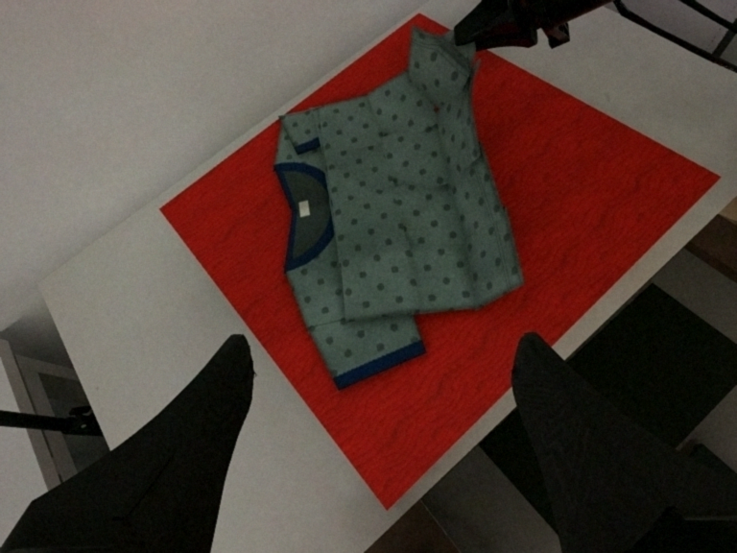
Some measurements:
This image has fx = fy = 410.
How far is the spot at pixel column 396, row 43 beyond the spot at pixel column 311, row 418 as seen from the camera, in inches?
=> 5.1
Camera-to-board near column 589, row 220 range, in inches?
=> 17.8
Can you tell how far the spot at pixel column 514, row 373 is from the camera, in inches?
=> 5.5
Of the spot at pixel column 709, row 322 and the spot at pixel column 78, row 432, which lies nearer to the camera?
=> spot at pixel column 709, row 322
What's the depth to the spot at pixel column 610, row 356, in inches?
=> 19.6
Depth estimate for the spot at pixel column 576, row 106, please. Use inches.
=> 20.5
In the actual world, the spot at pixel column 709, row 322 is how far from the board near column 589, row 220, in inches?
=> 8.4
